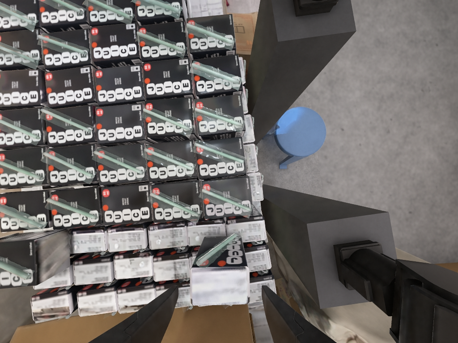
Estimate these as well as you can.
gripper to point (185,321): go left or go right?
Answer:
I'd say left.
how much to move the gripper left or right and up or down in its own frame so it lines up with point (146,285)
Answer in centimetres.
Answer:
To line the gripper up with point (146,285) in its own frame, it should move 9.6 centimetres left and 4.6 centimetres down.
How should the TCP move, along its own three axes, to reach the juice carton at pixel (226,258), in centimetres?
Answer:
Move 0.6 centimetres right, 2.1 centimetres up and 0.9 centimetres forward.
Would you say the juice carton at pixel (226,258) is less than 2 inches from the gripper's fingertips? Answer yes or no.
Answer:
Yes
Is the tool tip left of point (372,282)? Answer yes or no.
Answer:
Yes
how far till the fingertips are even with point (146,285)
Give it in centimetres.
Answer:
5.6 centimetres forward.
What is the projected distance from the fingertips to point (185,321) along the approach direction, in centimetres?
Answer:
Around 10.0 centimetres forward.
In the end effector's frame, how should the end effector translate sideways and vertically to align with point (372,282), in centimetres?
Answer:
The sideways and vertical offset from the gripper's axis to point (372,282) is 18.4 centimetres right and 3.9 centimetres down.
